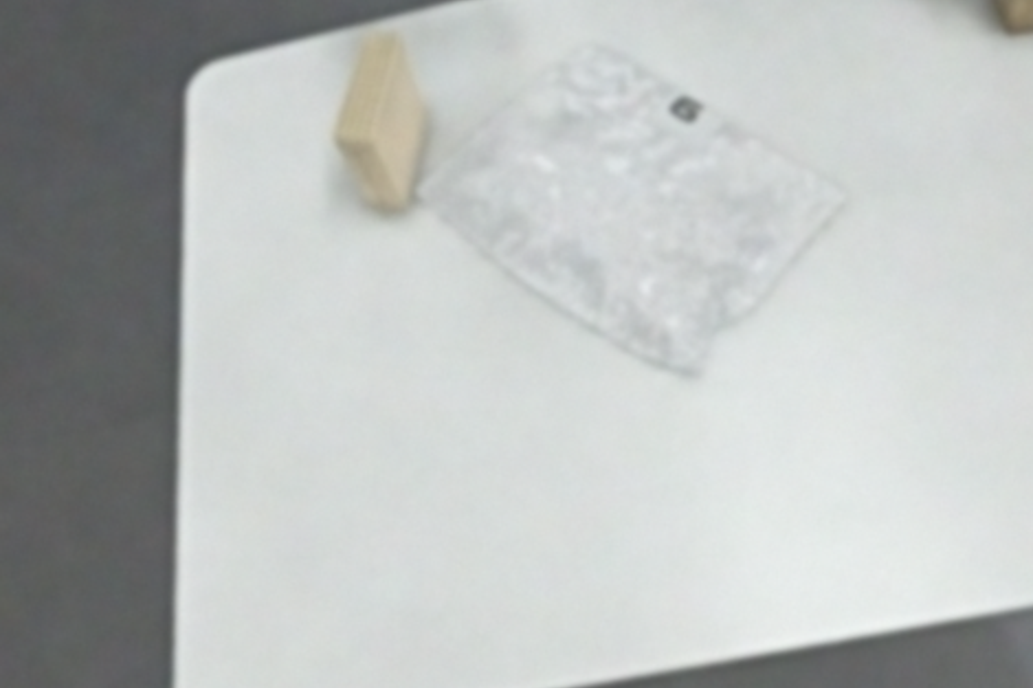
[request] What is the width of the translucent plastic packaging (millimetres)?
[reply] roughly 269 millimeters
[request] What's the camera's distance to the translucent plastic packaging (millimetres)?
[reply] I'd say 565 millimeters.
